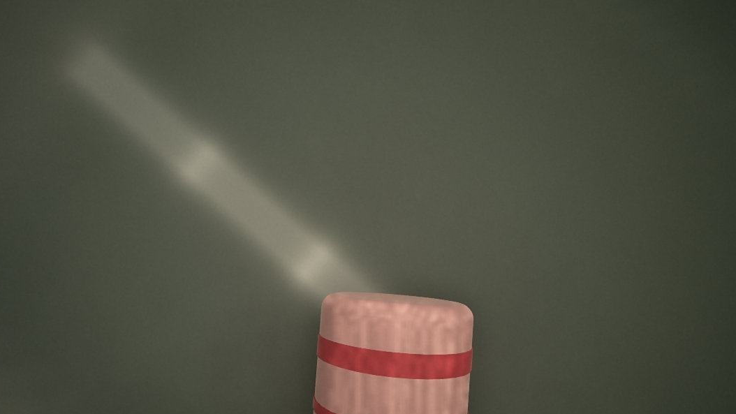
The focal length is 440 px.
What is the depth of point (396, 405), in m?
0.078
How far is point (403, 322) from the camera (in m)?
0.078
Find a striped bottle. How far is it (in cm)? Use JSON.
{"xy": [394, 412], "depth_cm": 7.8}
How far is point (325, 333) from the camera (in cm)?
8.7
